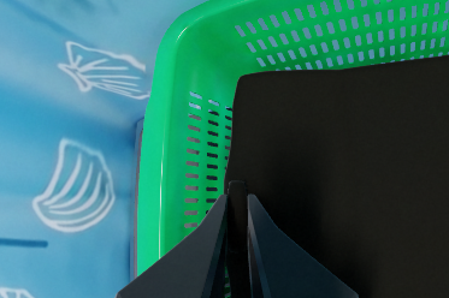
**Question:** What lateral and vertical jog brings the TCP onto the line toward the green plastic basket seen at (207, 58)?
**Answer:** Left: 0.02m, then up: 0.05m.

**Question:** Along the approach direction, how far must the gripper still advance to reach the green plastic basket seen at (207, 58)?
**Answer:** About 0.09m.

